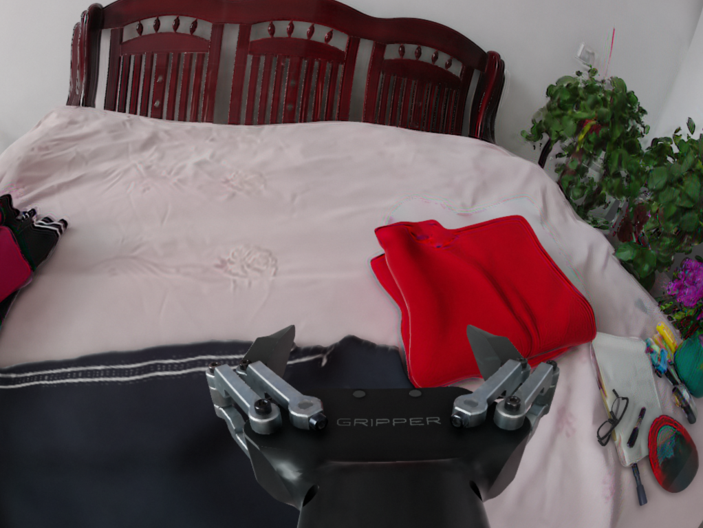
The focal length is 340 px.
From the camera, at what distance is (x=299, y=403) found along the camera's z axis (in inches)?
3.94

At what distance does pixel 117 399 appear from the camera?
12.57 inches

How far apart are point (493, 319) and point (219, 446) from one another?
1.289 ft

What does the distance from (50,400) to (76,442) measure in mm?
73

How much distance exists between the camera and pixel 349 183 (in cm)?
84.1

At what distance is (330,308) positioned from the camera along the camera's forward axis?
51.6 centimetres

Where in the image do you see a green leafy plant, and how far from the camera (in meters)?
(609,127), 0.839 meters

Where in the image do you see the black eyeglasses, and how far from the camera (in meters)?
[618, 407], 0.420 meters

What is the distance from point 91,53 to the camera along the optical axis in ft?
2.62

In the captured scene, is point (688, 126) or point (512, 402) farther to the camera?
point (688, 126)

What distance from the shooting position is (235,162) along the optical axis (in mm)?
839

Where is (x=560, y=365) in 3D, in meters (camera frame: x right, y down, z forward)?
(0.364, 0.181, 0.498)

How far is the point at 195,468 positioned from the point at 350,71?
1230 millimetres

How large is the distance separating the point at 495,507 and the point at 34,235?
86.1 cm

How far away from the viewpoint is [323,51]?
1044 mm

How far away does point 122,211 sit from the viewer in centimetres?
60.6

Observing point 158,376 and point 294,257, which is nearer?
point 158,376

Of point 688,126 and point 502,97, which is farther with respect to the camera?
point 502,97

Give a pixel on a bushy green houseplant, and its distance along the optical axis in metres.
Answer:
(684, 212), 0.637 metres

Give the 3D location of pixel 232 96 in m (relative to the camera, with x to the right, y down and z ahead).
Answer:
(-0.425, -0.580, 1.042)
